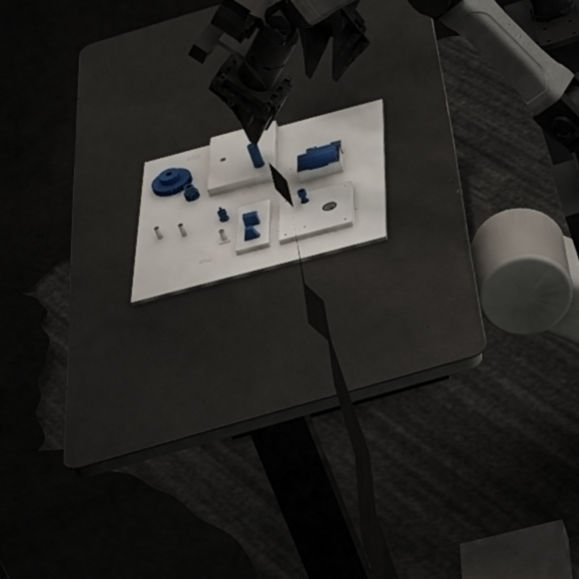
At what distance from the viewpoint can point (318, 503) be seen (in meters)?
4.251

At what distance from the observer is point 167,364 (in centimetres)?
421.0

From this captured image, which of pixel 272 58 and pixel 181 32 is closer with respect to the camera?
pixel 272 58

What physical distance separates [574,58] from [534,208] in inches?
40.00

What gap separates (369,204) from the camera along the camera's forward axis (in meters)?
4.374

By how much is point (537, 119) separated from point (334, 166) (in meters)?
0.390

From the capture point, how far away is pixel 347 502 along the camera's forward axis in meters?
5.082

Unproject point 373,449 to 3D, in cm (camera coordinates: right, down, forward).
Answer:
(14.5, 27.4, 518.0)

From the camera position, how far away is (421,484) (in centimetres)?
505.8

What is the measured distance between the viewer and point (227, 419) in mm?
4056

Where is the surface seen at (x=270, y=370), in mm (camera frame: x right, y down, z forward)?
(-27, 111, 4118)

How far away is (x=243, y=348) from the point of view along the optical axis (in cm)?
418.3

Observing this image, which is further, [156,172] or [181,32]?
[181,32]

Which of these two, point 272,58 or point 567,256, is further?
point 567,256

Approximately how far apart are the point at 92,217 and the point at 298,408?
696mm

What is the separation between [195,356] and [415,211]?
395mm

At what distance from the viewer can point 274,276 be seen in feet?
14.139
